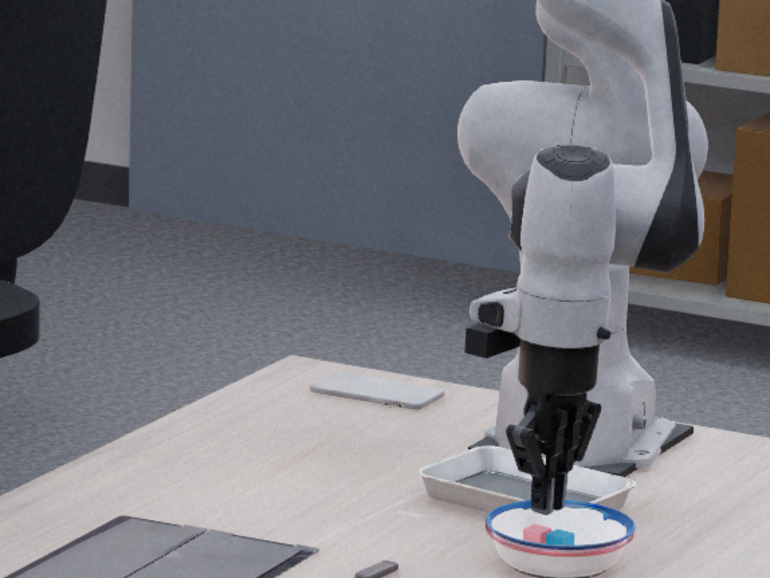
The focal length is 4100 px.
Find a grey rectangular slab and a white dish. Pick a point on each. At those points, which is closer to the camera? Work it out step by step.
Grey rectangular slab: pixel (357, 389), depth ~ 445.5 cm
White dish: pixel (558, 563), depth ~ 387.2 cm
Compare the depths: 387.2 < 445.5
Closer: white dish
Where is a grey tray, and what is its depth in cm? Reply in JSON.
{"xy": [488, 457], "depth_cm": 419.9}
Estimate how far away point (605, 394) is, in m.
4.212
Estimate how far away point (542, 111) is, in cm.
414.0
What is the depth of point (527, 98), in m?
4.151
